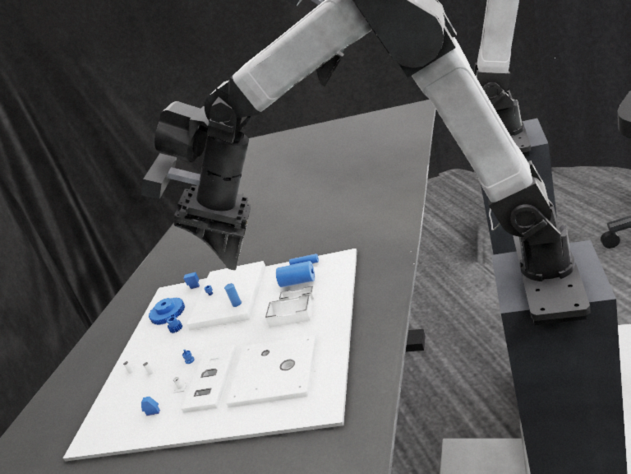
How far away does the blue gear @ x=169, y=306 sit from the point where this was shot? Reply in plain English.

The blue gear @ x=169, y=306 sits about 38.9 inches away.

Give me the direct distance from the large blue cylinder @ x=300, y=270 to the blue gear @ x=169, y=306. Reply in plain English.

Looks like 9.3 inches.

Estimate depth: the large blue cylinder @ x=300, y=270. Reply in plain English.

37.1 inches from the camera.

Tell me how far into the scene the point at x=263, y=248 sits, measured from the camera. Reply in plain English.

It's 44.2 inches away.

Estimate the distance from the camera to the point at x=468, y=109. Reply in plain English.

Maybe 27.0 inches.

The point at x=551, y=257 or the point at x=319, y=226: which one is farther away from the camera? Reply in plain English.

The point at x=319, y=226 is further.

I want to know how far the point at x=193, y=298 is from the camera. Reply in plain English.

The point at x=193, y=298 sits about 40.4 inches away.

